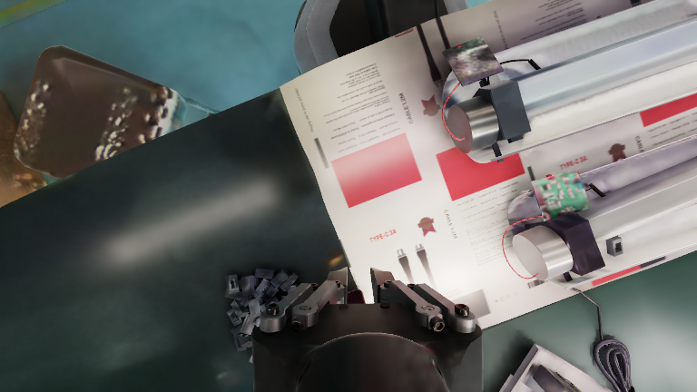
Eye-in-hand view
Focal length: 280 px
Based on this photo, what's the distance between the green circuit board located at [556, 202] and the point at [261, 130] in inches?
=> 12.5 in
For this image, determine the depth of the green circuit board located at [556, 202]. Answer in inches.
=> 11.0 in
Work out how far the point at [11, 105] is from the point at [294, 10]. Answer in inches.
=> 43.1 in
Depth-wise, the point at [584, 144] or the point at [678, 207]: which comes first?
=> the point at [678, 207]
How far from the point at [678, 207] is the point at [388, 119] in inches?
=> 11.3 in
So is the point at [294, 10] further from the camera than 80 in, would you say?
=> nope
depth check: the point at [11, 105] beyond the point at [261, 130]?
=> yep
